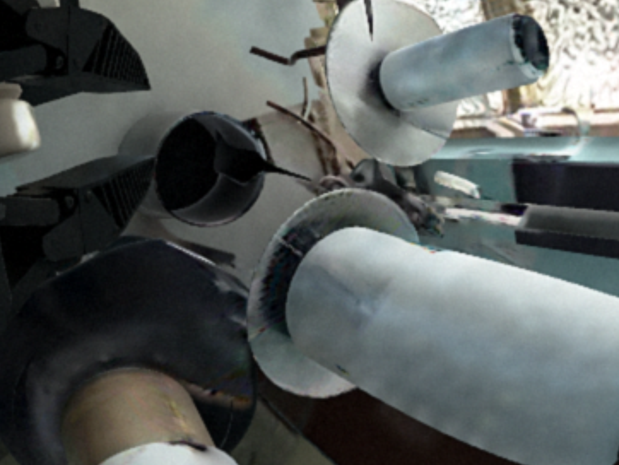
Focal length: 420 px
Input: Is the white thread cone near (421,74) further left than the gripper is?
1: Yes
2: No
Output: 2
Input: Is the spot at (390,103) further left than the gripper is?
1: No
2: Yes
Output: 1
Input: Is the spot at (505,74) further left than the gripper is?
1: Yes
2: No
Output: 2
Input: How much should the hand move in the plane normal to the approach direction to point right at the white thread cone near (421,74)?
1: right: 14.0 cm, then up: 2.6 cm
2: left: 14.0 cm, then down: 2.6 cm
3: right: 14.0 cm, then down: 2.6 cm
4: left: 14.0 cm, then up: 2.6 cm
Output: 1
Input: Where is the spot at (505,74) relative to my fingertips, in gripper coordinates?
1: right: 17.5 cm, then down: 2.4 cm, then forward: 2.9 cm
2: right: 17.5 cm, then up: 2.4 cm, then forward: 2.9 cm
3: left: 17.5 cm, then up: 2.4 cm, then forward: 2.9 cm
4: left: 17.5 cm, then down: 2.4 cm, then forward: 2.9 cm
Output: 2
